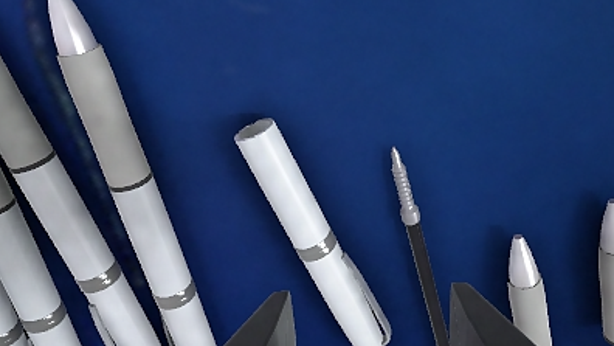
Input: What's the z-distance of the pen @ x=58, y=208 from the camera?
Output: 6.6 inches
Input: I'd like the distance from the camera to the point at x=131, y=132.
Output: 6.3 inches
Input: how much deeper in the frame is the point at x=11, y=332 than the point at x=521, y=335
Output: 4.5 inches
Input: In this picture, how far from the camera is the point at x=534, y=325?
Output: 7.0 inches
